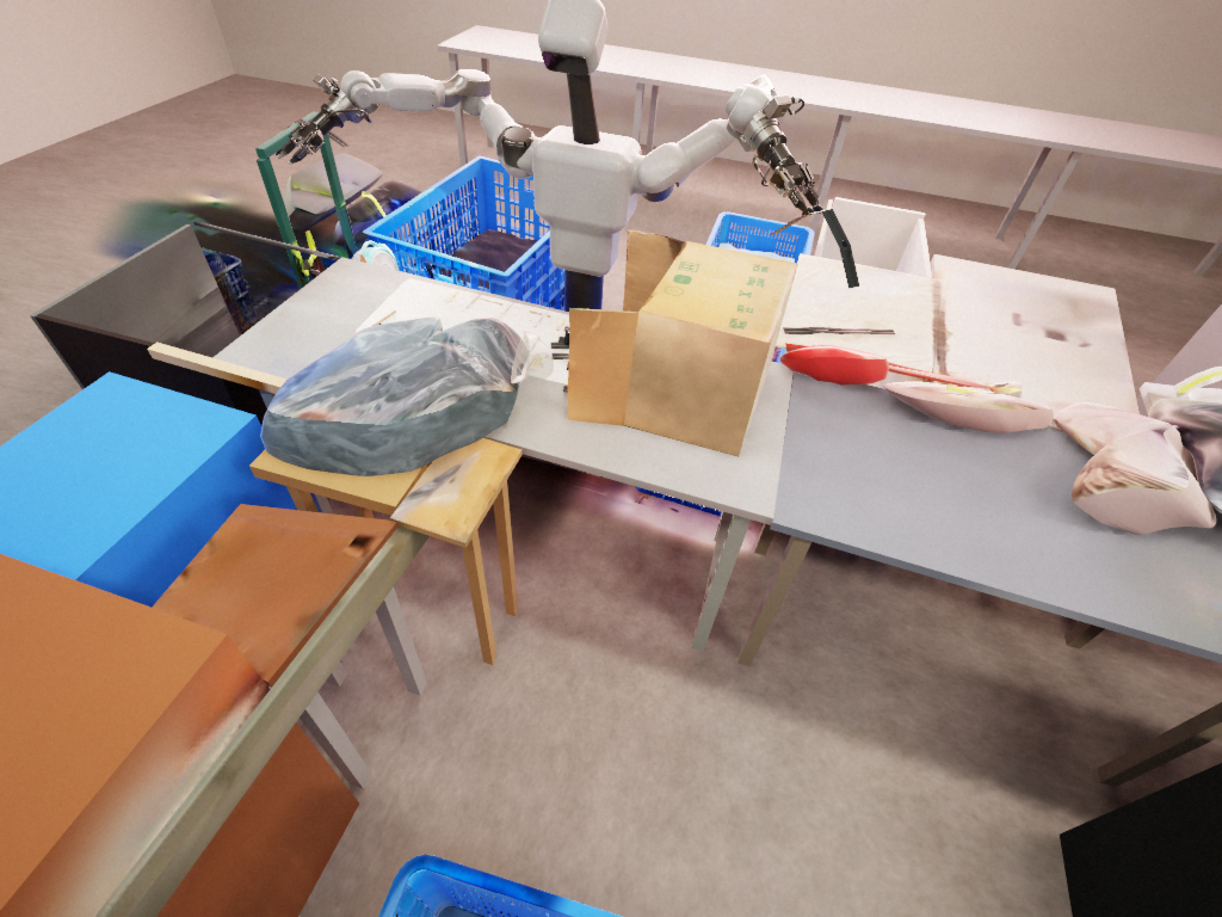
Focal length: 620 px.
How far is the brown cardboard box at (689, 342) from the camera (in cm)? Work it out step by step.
Physical size ≈ 45.6 cm
Opposite edges: (569, 316), (770, 360)
Size in pixels = √((770 − 569)² + (360 − 316)²) = 206 px
Depth = focal length × physical size ÷ size in pixels = 620 × 45.6 ÷ 206 = 137.2 cm
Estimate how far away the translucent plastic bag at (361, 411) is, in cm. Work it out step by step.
Physical size ≈ 68.0 cm
Opposite edges: (269, 454), (531, 333)
Size in pixels = √((531 − 269)² + (454 − 333)²) = 289 px
Depth = focal length × physical size ÷ size in pixels = 620 × 68.0 ÷ 289 = 145.9 cm
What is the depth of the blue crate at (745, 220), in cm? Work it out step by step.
Physical size ≈ 41.4 cm
Opposite edges: (713, 227), (811, 246)
Size in pixels = √((811 − 713)² + (246 − 227)²) = 100 px
Depth = focal length × physical size ÷ size in pixels = 620 × 41.4 ÷ 100 = 256.7 cm
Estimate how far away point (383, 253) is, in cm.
231.6
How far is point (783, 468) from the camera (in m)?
1.509
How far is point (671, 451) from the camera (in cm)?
152.4
